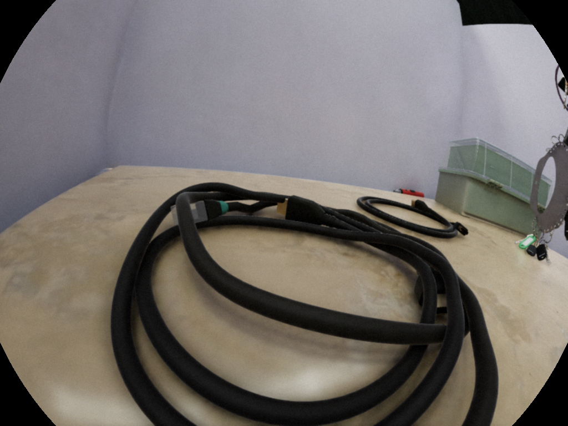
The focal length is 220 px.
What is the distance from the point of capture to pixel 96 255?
71 mm

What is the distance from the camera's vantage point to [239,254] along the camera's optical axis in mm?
105

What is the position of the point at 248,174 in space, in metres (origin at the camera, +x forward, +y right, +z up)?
(0.368, -0.062, 0.067)

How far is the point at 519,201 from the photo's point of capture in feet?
1.121

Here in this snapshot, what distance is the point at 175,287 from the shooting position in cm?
7.1

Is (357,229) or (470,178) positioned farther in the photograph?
(470,178)

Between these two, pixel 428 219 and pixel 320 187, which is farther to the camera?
pixel 320 187

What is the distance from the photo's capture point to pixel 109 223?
10.3 cm

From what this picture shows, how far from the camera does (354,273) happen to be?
0.104 m

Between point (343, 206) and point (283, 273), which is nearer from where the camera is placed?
point (283, 273)

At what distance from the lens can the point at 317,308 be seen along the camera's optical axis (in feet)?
0.164

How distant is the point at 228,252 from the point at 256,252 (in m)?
0.015

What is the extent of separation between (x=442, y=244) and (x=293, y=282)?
0.570 feet

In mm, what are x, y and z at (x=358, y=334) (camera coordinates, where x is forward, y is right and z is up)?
(45, 19, -30)

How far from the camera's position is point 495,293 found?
8.8 centimetres

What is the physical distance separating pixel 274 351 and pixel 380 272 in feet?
0.260

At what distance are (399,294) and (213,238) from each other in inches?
4.02
